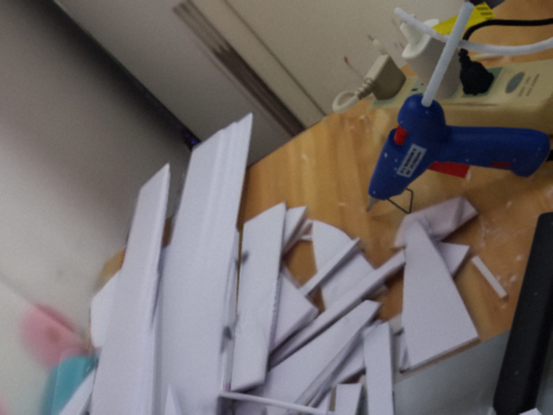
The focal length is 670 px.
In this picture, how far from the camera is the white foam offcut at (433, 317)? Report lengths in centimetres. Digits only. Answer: 45.6
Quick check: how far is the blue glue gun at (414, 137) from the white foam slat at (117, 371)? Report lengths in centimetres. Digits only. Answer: 33.3
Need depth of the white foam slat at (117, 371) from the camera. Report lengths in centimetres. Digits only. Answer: 60.2
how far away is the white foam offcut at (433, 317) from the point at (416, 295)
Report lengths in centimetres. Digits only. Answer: 2.6
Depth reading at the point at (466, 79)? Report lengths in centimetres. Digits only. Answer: 52.7
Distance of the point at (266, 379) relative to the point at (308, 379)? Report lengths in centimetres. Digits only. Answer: 4.2
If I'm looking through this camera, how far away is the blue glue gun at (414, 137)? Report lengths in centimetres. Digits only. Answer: 48.1
